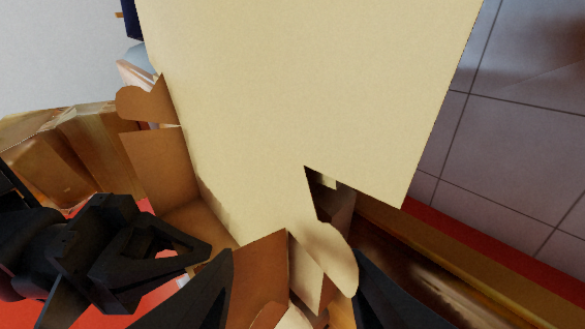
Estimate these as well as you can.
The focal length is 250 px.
Looking at the point at 176,150 and the point at 304,149, what sits nearer the lens is the point at 304,149.
The distance from the camera to the point at 166,152 is 9.3 inches.
The distance between the lens and the point at 386,150 is 2.7 inches.
As for the point at 265,50 and the point at 406,45, the farther away is the point at 265,50.
The camera depth at the point at 273,30 is 3.4 inches.
